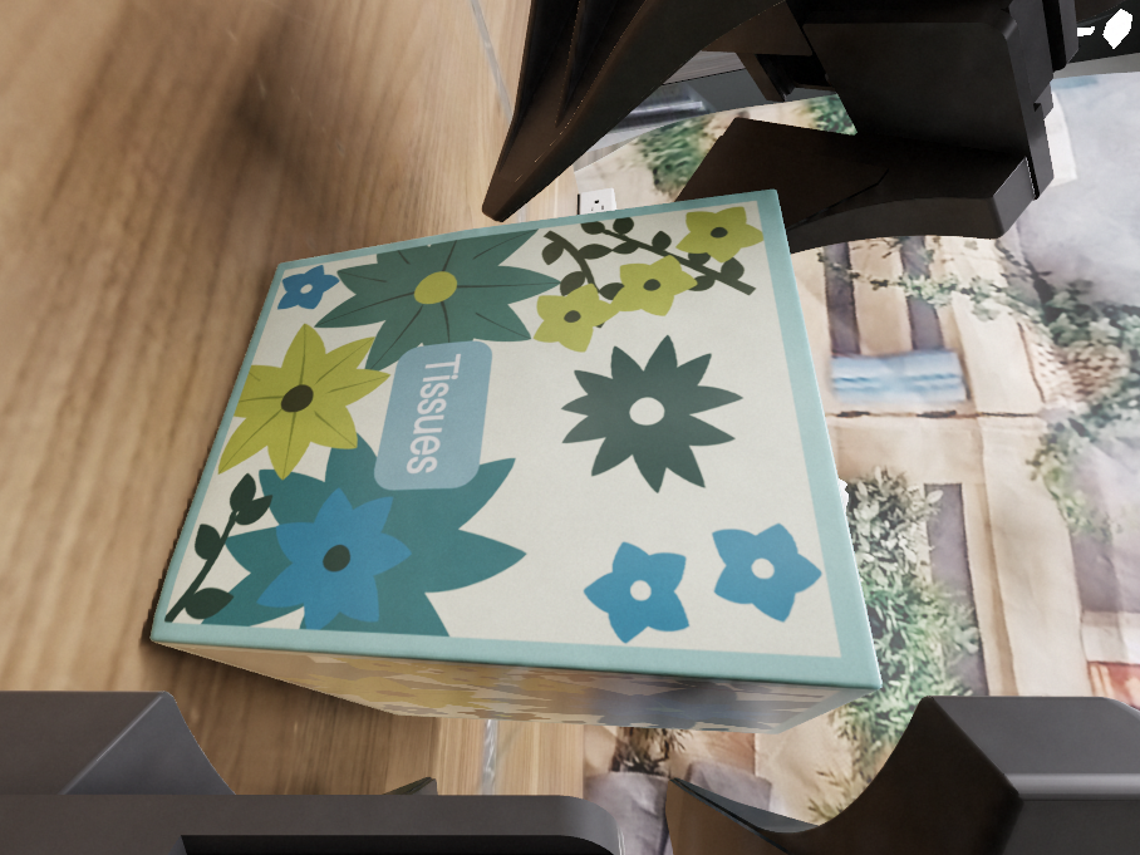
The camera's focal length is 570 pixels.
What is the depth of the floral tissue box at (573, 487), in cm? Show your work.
Physical span ≈ 12.9 cm
Opposite edges: (178, 540), (833, 453)
Span in pixels = √((833 − 178)² + (540 − 453)²) = 661 px
Depth = focal length × physical span ÷ span in pixels = 570 × 12.9 ÷ 661 = 11.1 cm
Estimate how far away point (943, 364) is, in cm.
57.5
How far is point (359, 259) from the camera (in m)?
0.149
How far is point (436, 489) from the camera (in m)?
0.111
